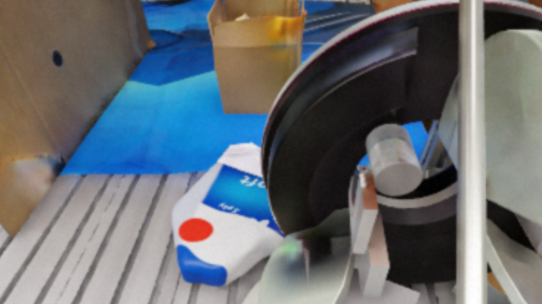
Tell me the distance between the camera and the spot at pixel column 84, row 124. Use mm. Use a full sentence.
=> The depth of the spot at pixel column 84, row 124 is 579 millimeters.
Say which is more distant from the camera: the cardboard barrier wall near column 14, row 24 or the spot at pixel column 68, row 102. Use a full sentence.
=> As for the cardboard barrier wall near column 14, row 24 and the spot at pixel column 68, row 102, the farther away is the spot at pixel column 68, row 102.
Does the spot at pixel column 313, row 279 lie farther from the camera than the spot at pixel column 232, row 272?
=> no
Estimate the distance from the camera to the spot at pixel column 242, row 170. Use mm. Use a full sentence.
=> As far as I can tell, the spot at pixel column 242, row 170 is 443 millimeters from the camera.
